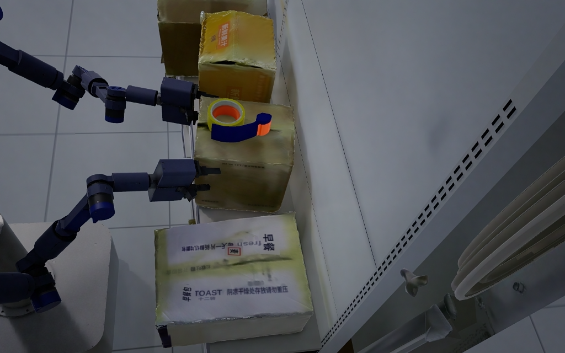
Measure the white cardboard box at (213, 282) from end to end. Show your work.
Actual span ≈ 37.3 cm
Edge pixels: (155, 290), (305, 270)
Span in the image = √((305 - 155)² + (290 - 270)²) = 151 px
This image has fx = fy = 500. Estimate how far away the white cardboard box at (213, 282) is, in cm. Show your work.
Distance = focal length · actual span / span in the image = 500 · 37.3 / 151 = 123.5 cm
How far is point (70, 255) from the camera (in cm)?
204.8
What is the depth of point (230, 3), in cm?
158.2
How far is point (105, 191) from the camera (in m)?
1.144
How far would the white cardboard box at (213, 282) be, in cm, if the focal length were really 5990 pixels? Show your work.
Distance = focal length · actual span / span in the image = 5990 · 37.3 / 151 = 1479.6 cm
